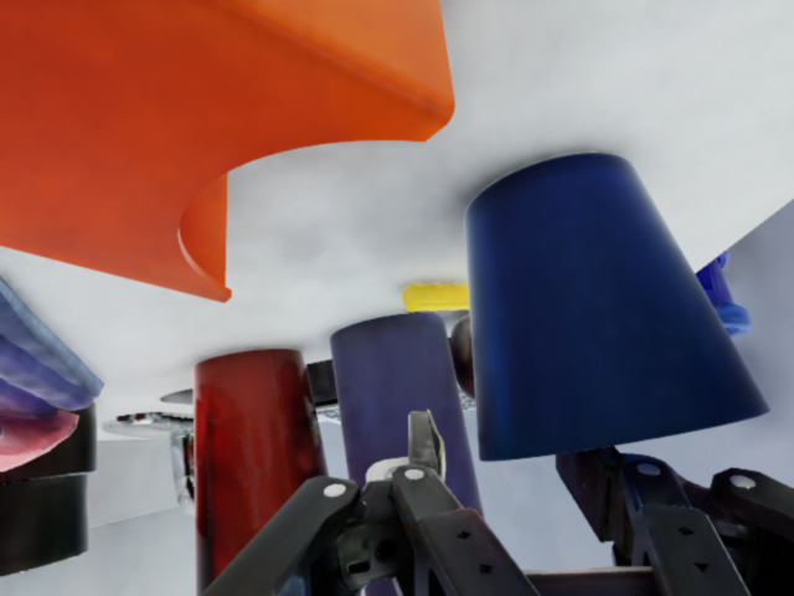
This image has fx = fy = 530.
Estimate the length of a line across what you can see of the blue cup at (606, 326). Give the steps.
Real size ≈ 7.9 cm
Opposite edges: (577, 152), (626, 443)
Size in pixels = √((626 - 577)² + (443 - 152)²) = 295 px
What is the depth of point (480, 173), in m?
0.154
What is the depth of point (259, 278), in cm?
20.6
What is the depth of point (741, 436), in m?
1.438
